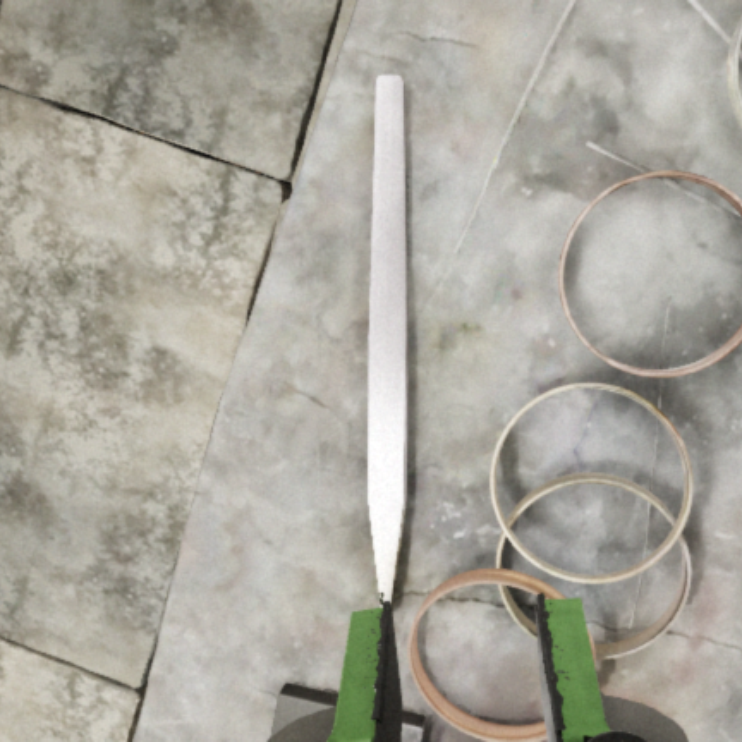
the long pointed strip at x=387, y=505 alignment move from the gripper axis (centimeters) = 2.5 to the left, 1.7 down
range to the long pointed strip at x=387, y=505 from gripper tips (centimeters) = 9.7
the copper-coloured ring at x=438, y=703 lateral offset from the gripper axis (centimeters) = 0.8 to the left
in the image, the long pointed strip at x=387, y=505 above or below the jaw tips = above
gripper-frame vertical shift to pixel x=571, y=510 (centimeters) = 2.0 down
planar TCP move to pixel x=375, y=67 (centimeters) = 2.8 to the left, 11.8 up
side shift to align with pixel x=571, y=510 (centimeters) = 3.5 to the right
